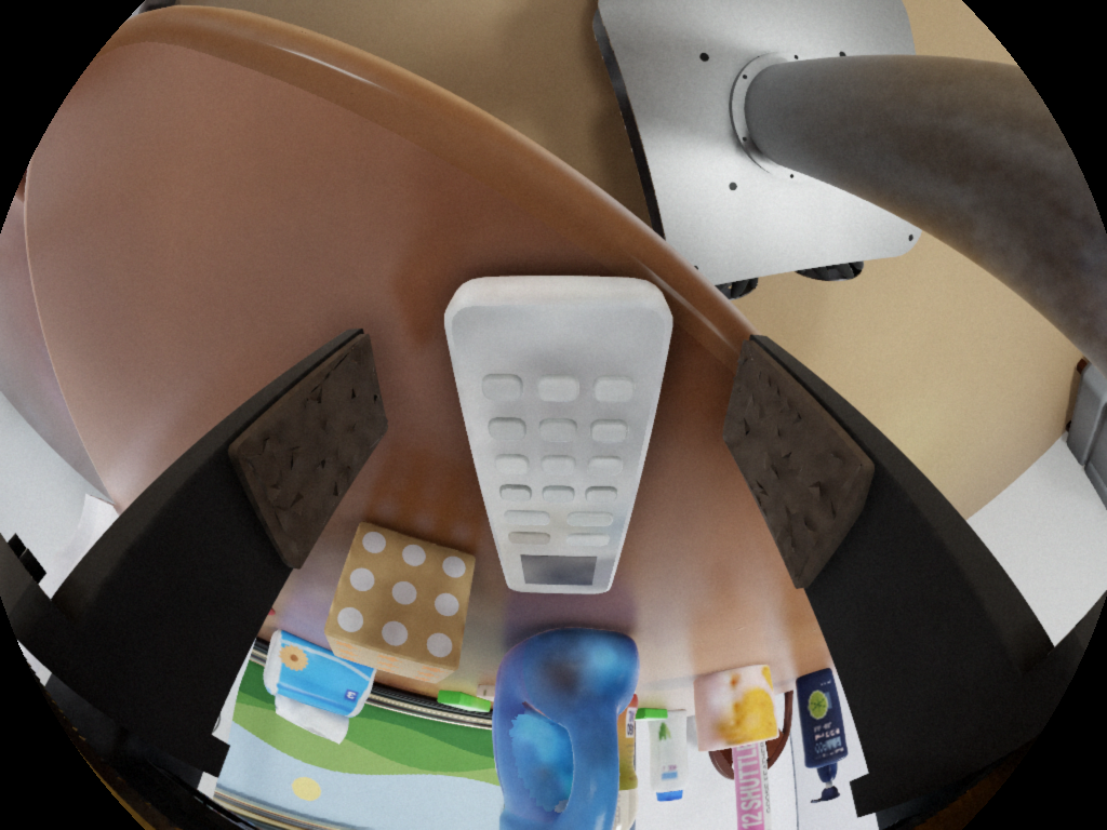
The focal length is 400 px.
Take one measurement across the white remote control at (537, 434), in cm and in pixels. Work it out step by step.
True span ≈ 4.4 cm
Opposite edges: (468, 434), (650, 434)
Apparent span = 650 − 468 = 182 px
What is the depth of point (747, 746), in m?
0.541
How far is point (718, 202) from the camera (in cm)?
47.2
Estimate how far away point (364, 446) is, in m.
0.078
